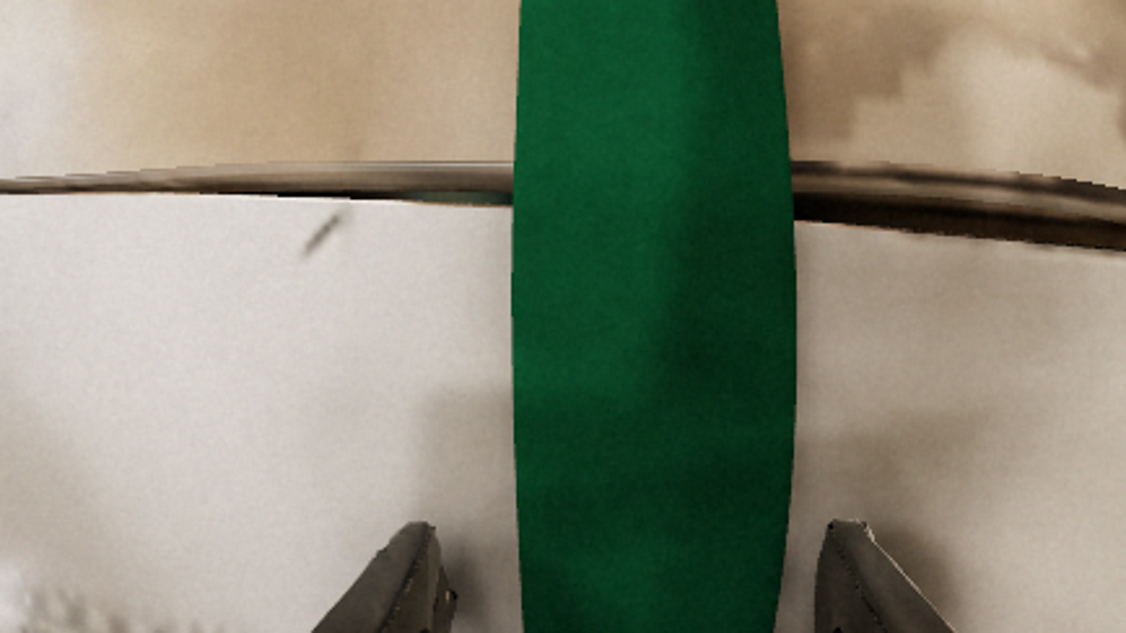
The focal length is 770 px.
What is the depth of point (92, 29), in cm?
12.2
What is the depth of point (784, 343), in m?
0.104
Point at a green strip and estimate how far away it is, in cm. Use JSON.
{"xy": [699, 125], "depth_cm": 10.8}
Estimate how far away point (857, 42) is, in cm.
10.9
